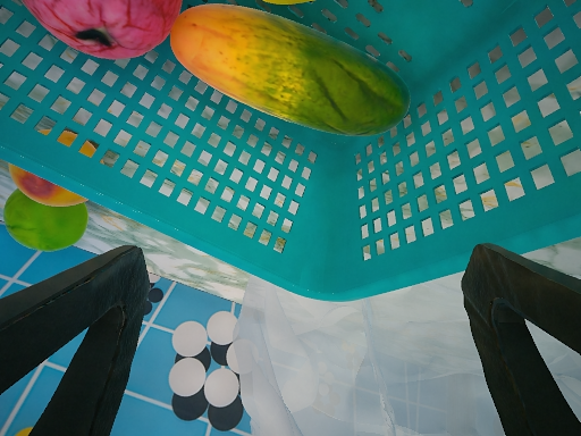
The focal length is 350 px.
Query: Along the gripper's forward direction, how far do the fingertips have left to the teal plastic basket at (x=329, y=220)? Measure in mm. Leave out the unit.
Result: 131
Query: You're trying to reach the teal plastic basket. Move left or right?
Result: right
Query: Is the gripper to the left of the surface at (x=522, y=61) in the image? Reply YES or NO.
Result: YES
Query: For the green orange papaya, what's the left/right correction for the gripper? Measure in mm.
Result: 1 to the left
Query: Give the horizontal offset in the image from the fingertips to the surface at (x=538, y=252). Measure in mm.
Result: 214 to the right
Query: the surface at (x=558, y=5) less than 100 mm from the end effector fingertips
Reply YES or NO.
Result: NO
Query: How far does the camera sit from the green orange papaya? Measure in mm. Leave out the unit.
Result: 161
